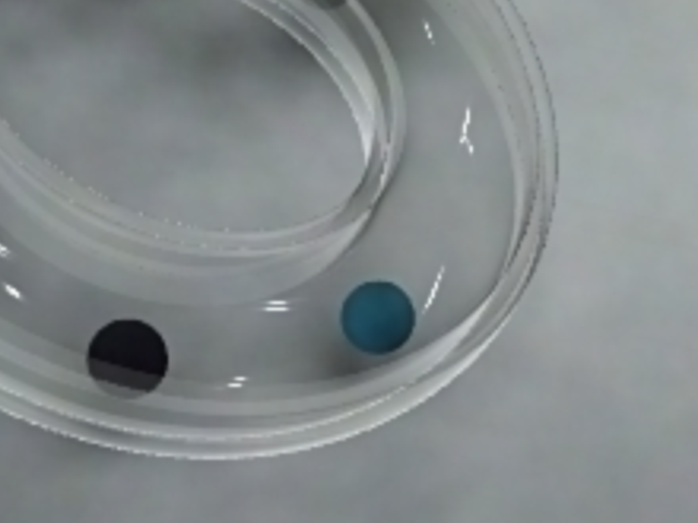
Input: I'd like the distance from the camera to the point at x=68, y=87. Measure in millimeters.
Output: Around 174 mm
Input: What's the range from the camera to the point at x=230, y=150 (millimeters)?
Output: Around 177 mm
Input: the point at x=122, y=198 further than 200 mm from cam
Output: No
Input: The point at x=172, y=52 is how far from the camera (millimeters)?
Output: Around 182 mm
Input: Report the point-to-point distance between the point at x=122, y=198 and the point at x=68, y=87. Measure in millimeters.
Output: Around 16 mm
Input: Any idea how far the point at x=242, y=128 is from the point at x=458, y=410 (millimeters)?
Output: Around 41 mm
